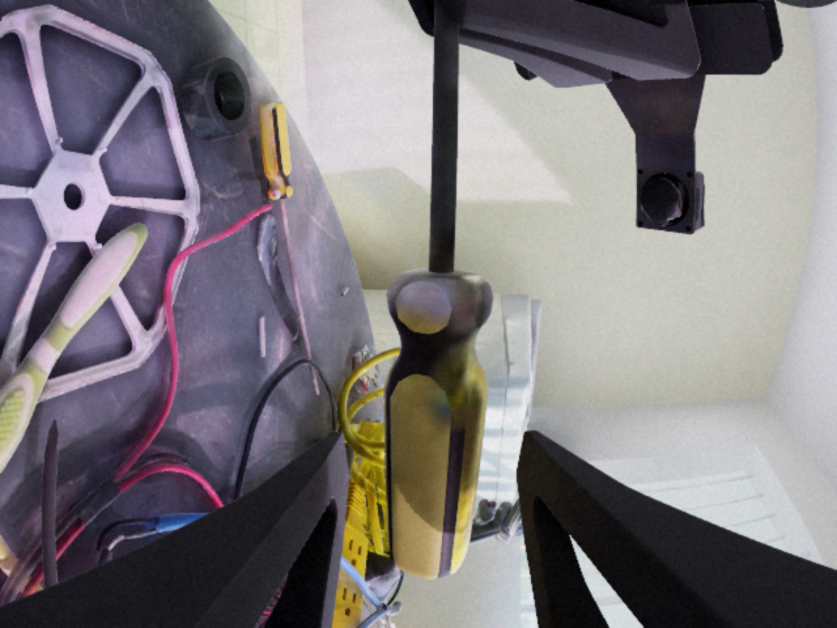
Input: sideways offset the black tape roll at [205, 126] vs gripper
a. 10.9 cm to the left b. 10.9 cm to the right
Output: a
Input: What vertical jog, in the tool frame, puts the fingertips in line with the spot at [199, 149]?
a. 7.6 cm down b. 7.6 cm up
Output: b
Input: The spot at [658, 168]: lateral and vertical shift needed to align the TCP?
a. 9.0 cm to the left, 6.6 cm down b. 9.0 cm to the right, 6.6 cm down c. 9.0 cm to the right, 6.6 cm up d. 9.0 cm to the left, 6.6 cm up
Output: c
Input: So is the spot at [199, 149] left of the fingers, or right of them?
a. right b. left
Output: b
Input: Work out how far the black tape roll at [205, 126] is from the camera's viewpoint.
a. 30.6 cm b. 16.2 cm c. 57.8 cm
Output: b
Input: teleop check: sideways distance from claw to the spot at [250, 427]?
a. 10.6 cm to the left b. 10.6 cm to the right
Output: a
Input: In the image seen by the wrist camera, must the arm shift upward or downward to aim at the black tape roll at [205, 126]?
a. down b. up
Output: b
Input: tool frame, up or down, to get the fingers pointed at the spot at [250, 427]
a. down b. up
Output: a
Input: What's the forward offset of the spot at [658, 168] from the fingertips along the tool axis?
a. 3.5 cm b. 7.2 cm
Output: b
